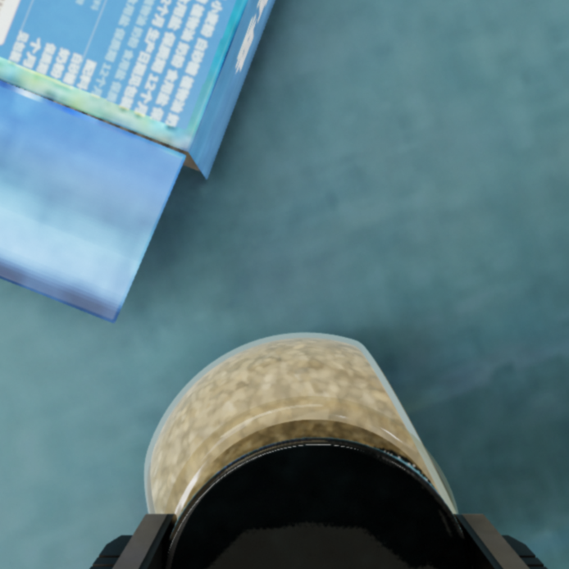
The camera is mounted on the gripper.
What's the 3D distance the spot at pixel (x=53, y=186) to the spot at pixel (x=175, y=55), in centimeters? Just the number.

5.3

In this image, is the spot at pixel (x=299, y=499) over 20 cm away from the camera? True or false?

false

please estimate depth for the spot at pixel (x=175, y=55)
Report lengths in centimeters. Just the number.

18.3

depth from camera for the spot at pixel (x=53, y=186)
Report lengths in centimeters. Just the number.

18.2

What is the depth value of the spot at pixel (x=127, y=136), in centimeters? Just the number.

18.3

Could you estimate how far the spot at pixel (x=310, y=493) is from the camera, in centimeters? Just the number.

12.7

